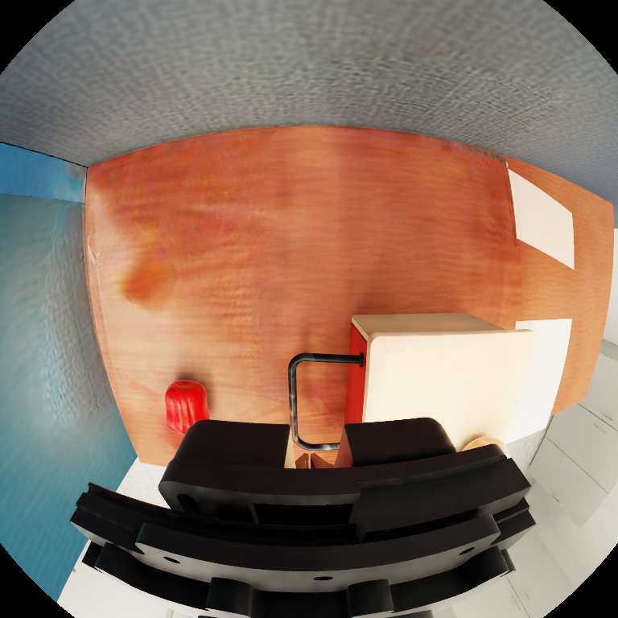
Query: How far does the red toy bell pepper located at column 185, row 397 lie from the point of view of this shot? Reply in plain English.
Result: In camera coordinates, the red toy bell pepper located at column 185, row 397 has a depth of 22.8 centimeters.
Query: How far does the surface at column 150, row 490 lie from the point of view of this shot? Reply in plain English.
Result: In camera coordinates, the surface at column 150, row 490 has a depth of 126.6 centimeters.
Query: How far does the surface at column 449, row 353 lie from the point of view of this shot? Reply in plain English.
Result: In camera coordinates, the surface at column 449, row 353 has a depth of 16.4 centimeters.
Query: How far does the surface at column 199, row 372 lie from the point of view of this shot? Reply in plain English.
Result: In camera coordinates, the surface at column 199, row 372 has a depth of 26.1 centimeters.
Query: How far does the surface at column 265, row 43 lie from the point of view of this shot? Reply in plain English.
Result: In camera coordinates, the surface at column 265, row 43 has a depth of 9.5 centimeters.
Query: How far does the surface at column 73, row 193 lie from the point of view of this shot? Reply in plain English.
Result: In camera coordinates, the surface at column 73, row 193 has a depth of 18.7 centimeters.
